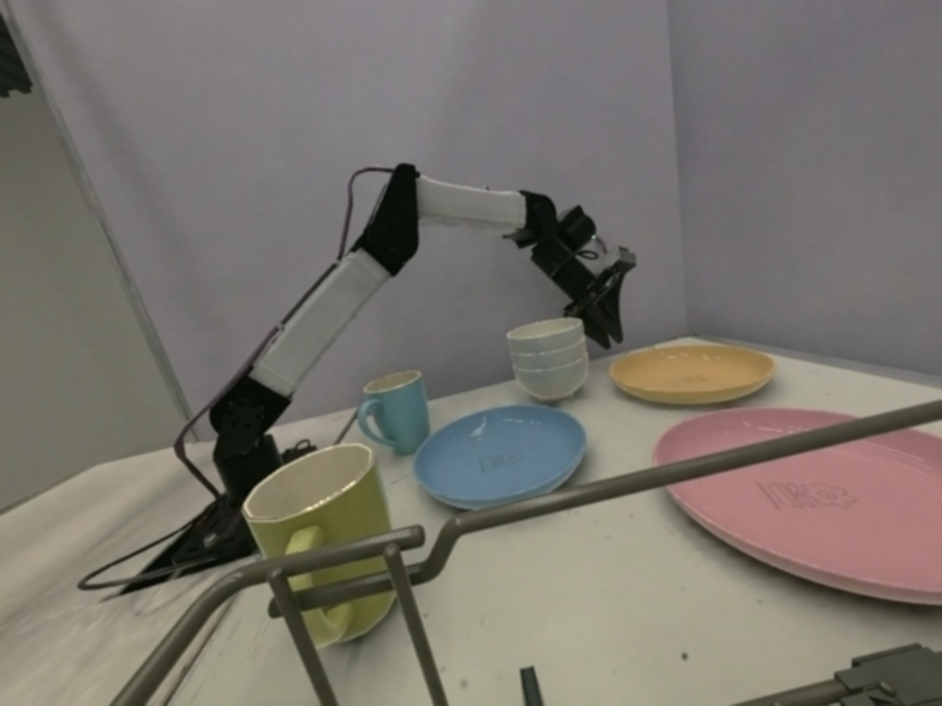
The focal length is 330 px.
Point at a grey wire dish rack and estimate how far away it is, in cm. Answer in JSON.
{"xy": [180, 635], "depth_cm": 5.9}
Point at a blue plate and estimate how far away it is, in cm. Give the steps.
Location: (509, 467)
Edges: (414, 475), (586, 434)
Size in the image = sqrt((586 - 414)^2 + (475 - 434)^2) = 177 px
Actual size: about 19.5 cm
Distance = focal length * actual size / size in the image = 330 * 19.5 / 177 = 36.4 cm
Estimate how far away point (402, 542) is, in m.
0.070
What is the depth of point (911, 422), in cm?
7.4
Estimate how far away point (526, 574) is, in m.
0.238
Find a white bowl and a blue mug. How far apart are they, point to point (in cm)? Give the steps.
White bowl: at (528, 343), depth: about 47.0 cm
Blue mug: at (401, 419), depth: about 42.9 cm
Difference in the image plane: about 20.0 cm
Depth difference = 47.0 - 42.9 = 4.1 cm
Total distance = sqrt(difference in the image plane^2 + depth difference^2) = sqrt(20.0^2 + 4.1^2) = 20.4 cm
